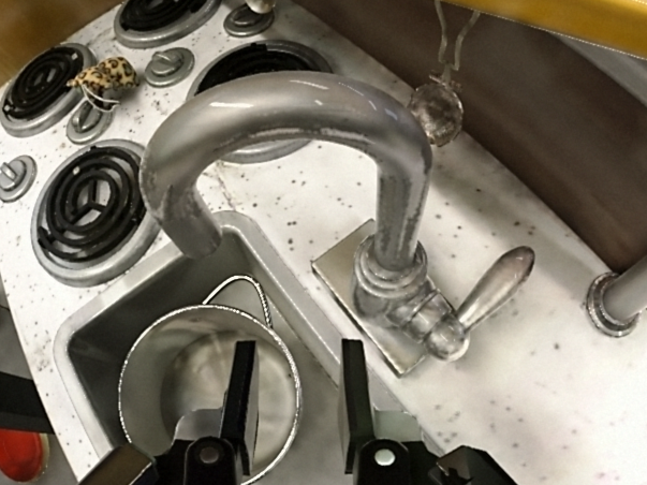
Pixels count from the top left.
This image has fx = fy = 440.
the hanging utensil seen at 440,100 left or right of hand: right
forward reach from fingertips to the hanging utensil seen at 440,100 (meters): 0.146
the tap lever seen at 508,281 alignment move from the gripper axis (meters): right 0.106, then down 0.024
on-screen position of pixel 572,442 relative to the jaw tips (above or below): below
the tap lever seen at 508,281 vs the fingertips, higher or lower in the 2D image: higher
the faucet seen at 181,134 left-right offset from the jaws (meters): left 0.031
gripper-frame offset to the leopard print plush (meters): left 0.181, then up 0.049, then forward 0.275
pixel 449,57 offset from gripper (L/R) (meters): right 0.102
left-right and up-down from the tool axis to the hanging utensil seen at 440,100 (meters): right 0.081, then up 0.050
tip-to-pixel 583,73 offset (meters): right 0.147, then up 0.080, then forward 0.104
